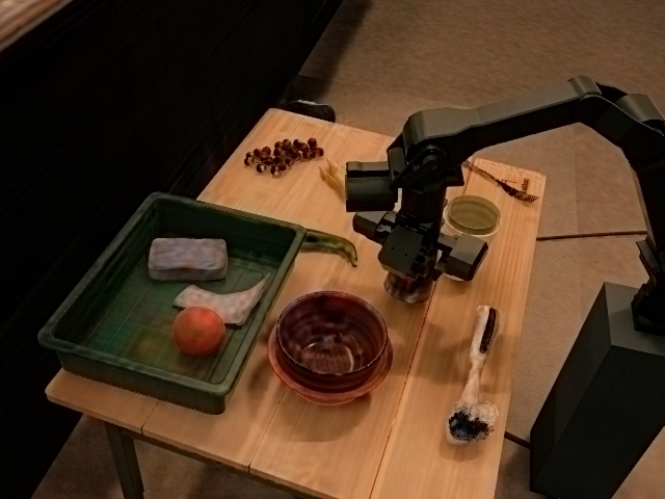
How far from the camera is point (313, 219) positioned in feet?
3.809

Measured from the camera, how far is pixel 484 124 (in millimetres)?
778

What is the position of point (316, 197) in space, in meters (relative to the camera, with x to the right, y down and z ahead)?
(-0.029, -0.095, 1.209)

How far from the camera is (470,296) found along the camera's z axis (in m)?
1.053

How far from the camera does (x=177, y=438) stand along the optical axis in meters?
0.831

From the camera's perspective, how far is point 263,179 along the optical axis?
4.054 feet

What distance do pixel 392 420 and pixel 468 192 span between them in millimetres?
532

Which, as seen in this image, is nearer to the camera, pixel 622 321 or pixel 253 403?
pixel 253 403

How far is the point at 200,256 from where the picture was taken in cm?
102.1

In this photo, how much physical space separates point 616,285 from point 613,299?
0.037 metres

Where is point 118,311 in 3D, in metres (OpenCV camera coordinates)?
(-0.307, 0.089, 0.966)

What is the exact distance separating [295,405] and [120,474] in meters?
0.366

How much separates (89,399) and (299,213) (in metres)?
0.475

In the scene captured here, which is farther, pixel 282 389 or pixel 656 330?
pixel 656 330

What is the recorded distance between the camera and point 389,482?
0.809m

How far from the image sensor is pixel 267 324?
0.978 m

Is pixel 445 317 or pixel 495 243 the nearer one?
pixel 445 317
